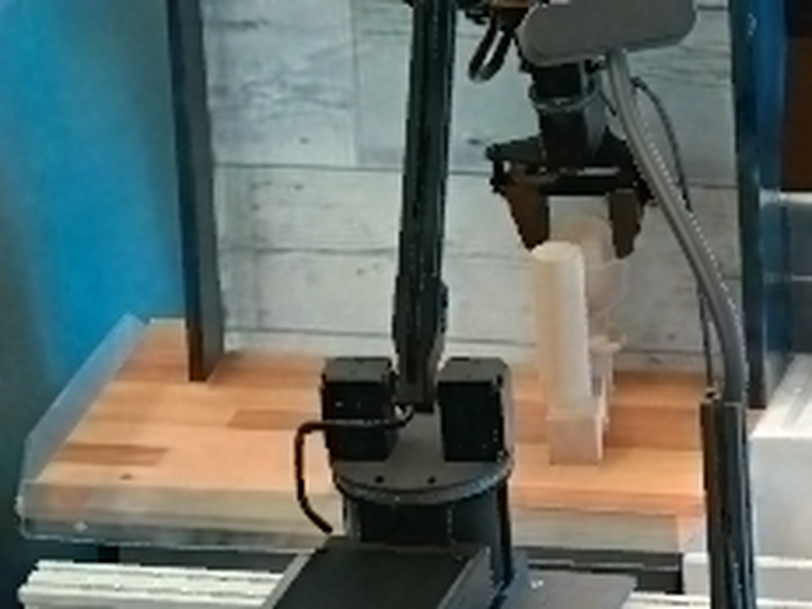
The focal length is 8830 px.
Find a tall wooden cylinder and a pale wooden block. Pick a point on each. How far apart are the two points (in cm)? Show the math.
Tall wooden cylinder: pixel (551, 267), depth ≈ 500.7 cm
Pale wooden block: pixel (582, 446), depth ≈ 504.1 cm
Difference in the image plane ≈ 10.1 cm
Depth difference = 504.1 − 500.7 = 3.4 cm
Distance = √(difference in the image plane² + depth difference²) = √(10.1² + 3.4²) = 10.7 cm
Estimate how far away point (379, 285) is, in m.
5.175
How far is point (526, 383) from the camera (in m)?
5.157
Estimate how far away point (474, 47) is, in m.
5.098
